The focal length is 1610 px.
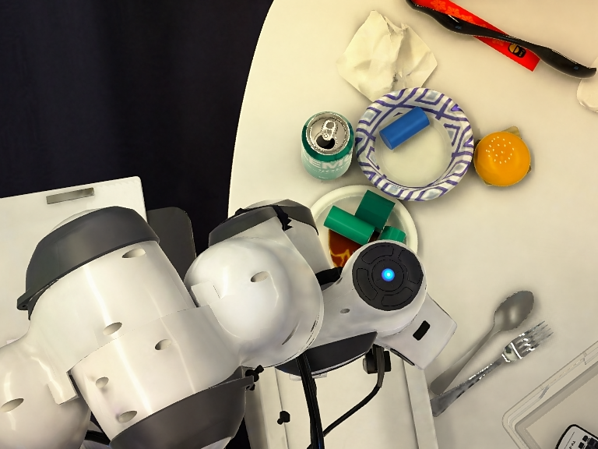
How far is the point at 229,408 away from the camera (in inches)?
48.09

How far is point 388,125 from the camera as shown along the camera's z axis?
2.088 metres

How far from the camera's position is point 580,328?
2.059 metres

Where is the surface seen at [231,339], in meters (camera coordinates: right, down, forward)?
(-0.053, 0.090, 1.261)

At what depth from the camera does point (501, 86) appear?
2.121 metres

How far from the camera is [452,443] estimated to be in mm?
2032

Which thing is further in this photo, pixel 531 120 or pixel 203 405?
pixel 531 120

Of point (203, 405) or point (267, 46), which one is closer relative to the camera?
point (203, 405)

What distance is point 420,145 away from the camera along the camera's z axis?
2102 millimetres

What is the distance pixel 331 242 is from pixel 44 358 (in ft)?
2.814

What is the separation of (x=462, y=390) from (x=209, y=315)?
84.4cm

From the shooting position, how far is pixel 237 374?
1.245 metres

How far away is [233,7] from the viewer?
292.9 cm

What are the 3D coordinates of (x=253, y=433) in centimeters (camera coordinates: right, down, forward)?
(-5.8, 26.4, 203.6)

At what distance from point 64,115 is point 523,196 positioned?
3.551 feet

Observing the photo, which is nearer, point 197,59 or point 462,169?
point 462,169

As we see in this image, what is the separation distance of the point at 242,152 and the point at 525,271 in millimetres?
398
